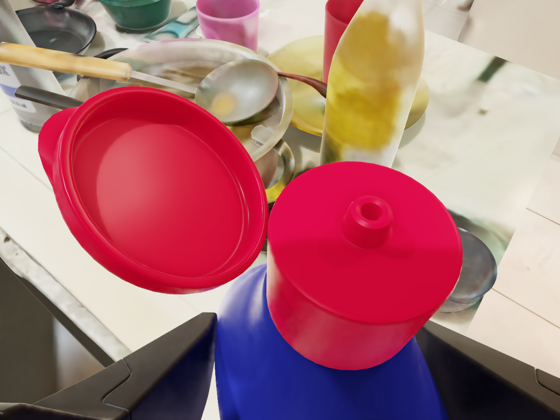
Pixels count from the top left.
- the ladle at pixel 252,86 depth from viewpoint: 41.3 centimetres
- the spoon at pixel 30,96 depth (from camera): 35.9 centimetres
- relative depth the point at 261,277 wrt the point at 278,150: -27.8 centimetres
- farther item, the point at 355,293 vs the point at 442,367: the point at 442,367
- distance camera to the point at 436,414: 7.2 centimetres
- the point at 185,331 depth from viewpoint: 8.7 centimetres
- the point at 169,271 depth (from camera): 4.3 centimetres
